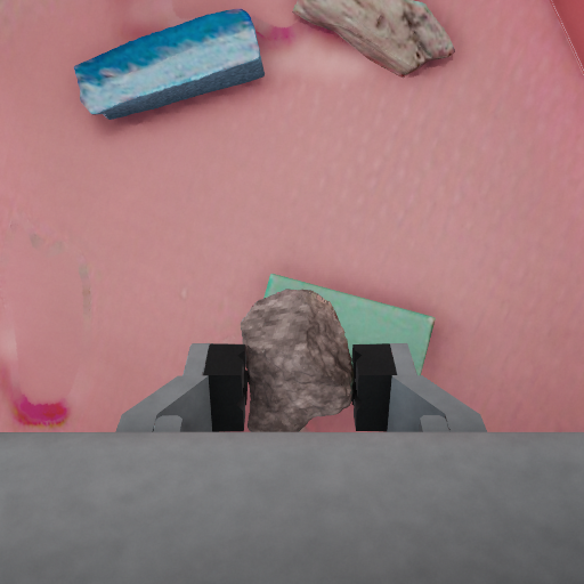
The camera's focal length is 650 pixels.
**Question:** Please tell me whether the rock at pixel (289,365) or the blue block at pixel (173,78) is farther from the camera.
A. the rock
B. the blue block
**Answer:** B.

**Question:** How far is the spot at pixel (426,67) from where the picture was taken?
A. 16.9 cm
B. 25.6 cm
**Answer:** B.

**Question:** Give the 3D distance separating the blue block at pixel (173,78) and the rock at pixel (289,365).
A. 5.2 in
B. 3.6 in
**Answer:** A.

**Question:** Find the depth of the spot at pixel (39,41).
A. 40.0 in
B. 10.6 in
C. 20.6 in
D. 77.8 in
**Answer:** B.

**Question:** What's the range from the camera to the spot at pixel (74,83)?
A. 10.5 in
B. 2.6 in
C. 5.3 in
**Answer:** A.

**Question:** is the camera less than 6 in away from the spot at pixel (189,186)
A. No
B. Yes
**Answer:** A.

